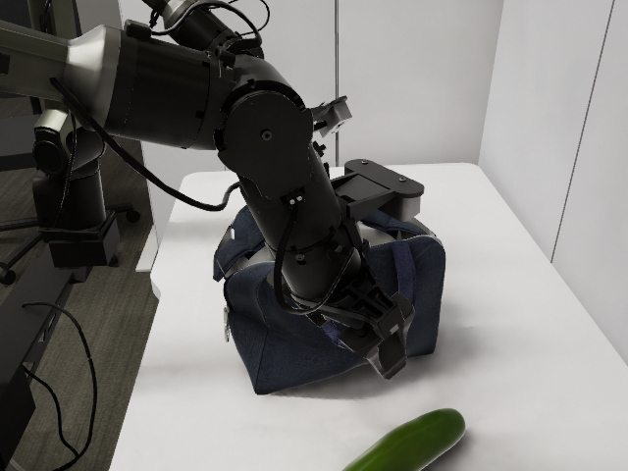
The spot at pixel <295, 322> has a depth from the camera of 25.1 in.
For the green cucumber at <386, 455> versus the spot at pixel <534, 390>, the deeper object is the spot at pixel <534, 390>.
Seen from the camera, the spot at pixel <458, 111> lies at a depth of 49.3 in.
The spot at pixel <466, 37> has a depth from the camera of 46.6 in.
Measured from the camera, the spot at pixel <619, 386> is 27.3 in away.
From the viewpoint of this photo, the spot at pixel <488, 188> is 45.8 in away.
